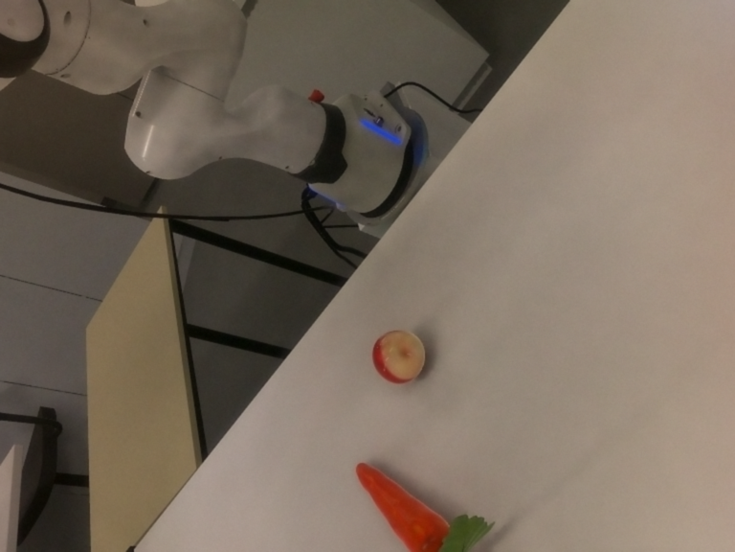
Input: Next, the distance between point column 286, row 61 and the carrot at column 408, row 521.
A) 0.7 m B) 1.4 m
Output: B
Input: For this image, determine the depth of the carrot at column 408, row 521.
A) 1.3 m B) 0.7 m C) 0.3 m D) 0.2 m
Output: B
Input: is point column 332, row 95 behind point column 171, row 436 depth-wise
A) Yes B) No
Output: A
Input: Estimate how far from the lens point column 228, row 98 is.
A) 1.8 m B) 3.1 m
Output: A
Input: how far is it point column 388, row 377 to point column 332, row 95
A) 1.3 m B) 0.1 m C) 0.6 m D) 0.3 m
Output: A
